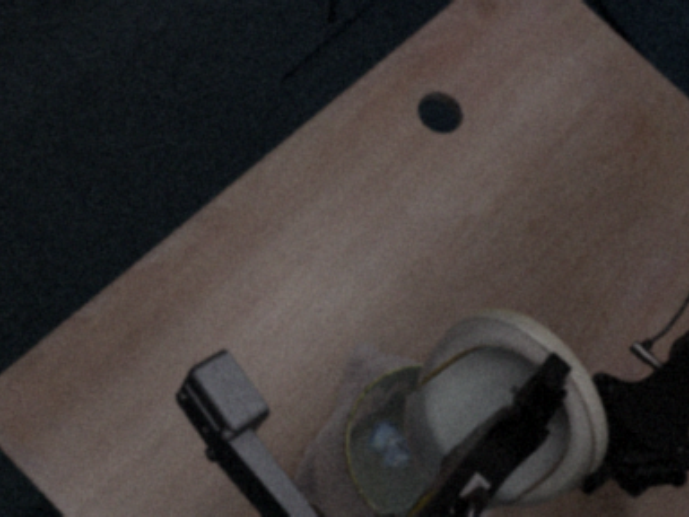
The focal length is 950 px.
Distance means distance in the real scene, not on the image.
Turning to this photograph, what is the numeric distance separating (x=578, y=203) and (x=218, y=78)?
32.82 inches

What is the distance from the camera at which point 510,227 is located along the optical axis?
988 millimetres

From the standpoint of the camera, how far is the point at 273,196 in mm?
943

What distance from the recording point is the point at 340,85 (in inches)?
66.99

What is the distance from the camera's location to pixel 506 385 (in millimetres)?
613

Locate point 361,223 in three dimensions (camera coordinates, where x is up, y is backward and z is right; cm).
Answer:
(3.5, -95.3, 1.7)

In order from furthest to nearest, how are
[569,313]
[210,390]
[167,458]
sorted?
[569,313]
[167,458]
[210,390]

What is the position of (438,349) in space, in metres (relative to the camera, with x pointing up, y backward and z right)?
(-0.060, -0.630, 0.063)

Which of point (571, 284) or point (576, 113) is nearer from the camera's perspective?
point (571, 284)

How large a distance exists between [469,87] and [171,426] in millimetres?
485

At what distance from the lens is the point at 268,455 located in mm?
489

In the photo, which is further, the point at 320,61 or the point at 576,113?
the point at 320,61

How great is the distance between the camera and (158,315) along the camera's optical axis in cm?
87.6

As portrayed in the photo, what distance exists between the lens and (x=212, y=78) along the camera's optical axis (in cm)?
165.3

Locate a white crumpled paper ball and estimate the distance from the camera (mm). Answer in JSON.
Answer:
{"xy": [383, 440], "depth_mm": 845}

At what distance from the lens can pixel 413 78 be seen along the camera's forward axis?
3.374 feet

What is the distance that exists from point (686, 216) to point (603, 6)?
0.962 metres

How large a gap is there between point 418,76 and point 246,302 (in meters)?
0.324
